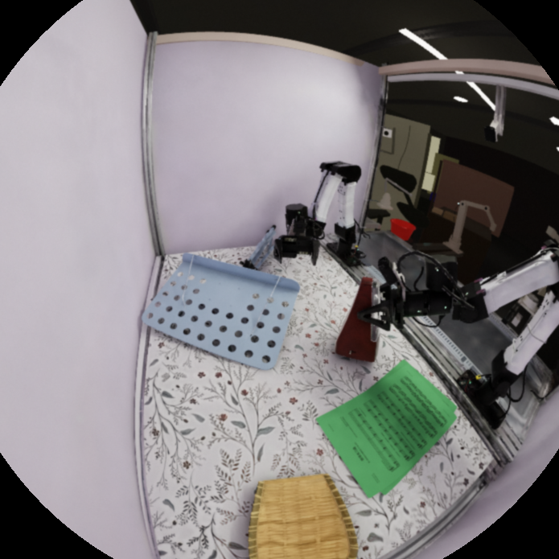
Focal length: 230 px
Input: Need depth of the green sheet music at (416,417) from the camera. Give it in millimeters. Number only.
Output: 390
Input: Need depth of the yellow brown woven mat at (283,519) from the camera. Give it in millimeters. Number only.
Output: 228
Input: Need depth of the dark red metronome at (357,331) from the camera. Give it in millimeters. Number only.
Output: 495
Input: Need depth of the light blue perforated panel at (238,293) from the camera. Give it in millimeters. Number only.
Output: 649
Input: Need depth of the surface at (318,178) from the camera. Give it in millimeters. Number only.
Output: 976
